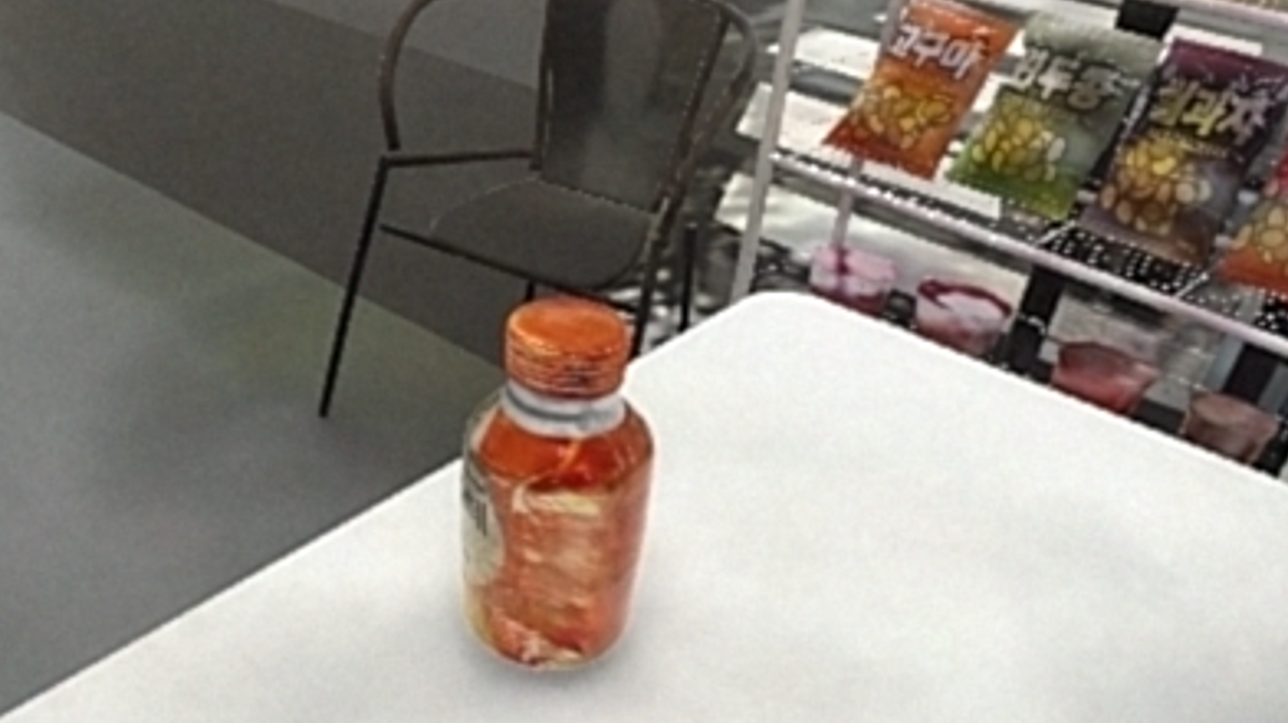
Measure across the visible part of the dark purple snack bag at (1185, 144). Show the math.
Actual span: about 13.4 cm
Opposite edges: (1136, 118), (1246, 177)
Apparent span = sqrt((1246 - 1136)^2 + (177 - 118)^2) = 125 px
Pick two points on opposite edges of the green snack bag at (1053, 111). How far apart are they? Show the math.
Actual span: about 14.5 cm
Opposite edges: (1002, 84), (1110, 141)
Apparent span = sqrt((1110 - 1002)^2 + (141 - 84)^2) = 122 px
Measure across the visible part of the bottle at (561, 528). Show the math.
Actual span: about 6.3 cm
Opposite edges: (460, 516), (643, 538)
Apparent span = sqrt((643 - 460)^2 + (538 - 516)^2) = 184 px
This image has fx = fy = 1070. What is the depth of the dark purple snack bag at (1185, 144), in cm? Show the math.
Depth = focal length * actual span / apparent span = 1070 * 13.4 / 125 = 114.7 cm
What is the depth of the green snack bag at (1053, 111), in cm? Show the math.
Depth = focal length * actual span / apparent span = 1070 * 14.5 / 122 = 127.2 cm
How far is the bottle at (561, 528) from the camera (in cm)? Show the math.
Depth = focal length * actual span / apparent span = 1070 * 6.3 / 184 = 36.6 cm
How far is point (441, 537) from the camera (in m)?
0.453
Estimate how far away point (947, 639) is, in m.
0.429
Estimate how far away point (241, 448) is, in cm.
183.3
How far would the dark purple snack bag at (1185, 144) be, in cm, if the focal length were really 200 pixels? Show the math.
Depth = focal length * actual span / apparent span = 200 * 13.4 / 125 = 21.4 cm
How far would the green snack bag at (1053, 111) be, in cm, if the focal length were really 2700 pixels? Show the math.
Depth = focal length * actual span / apparent span = 2700 * 14.5 / 122 = 320.9 cm
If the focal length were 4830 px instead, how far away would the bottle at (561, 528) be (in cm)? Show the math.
Depth = focal length * actual span / apparent span = 4830 * 6.3 / 184 = 165.4 cm
